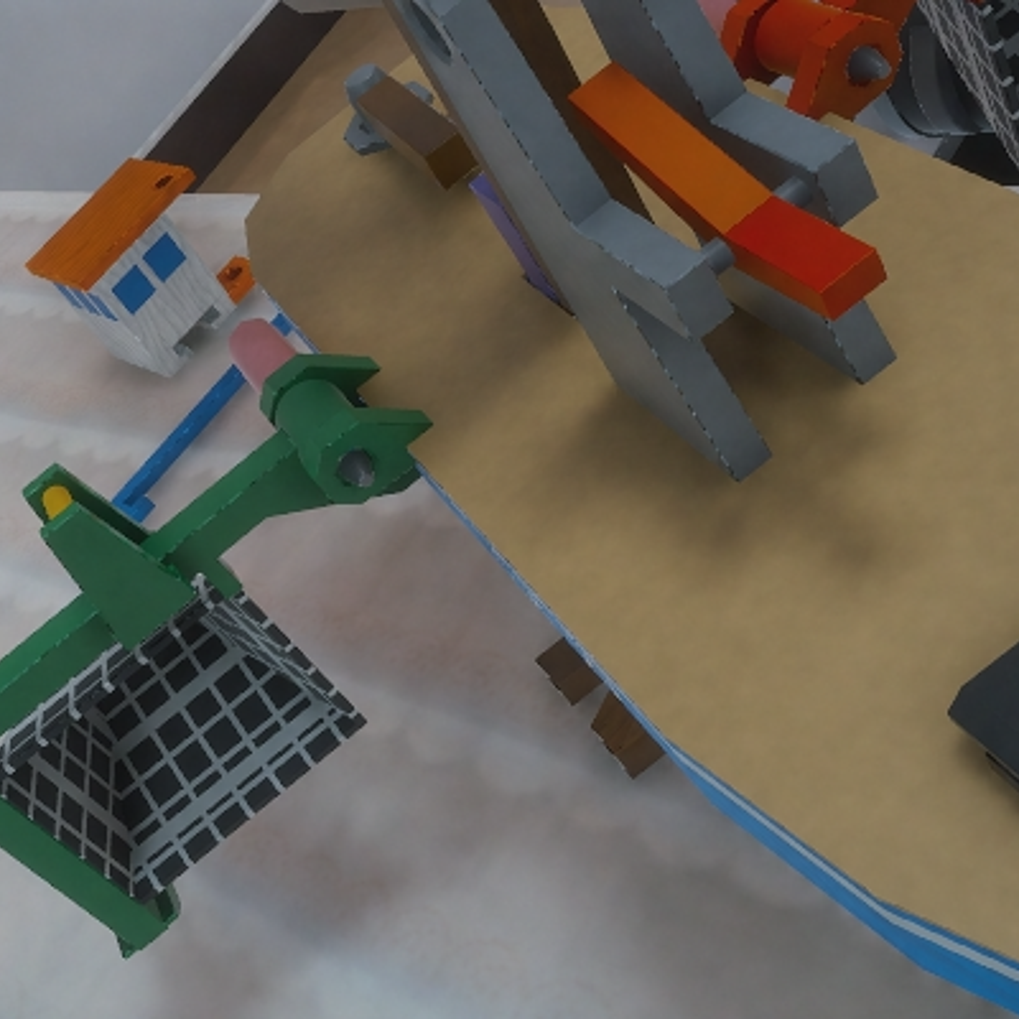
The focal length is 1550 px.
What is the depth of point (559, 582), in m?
0.28
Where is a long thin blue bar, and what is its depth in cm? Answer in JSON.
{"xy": [164, 459], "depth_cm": 64.0}
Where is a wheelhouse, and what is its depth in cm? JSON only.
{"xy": [133, 304], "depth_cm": 66.9}
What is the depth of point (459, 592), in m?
0.50
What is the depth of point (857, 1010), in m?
0.34
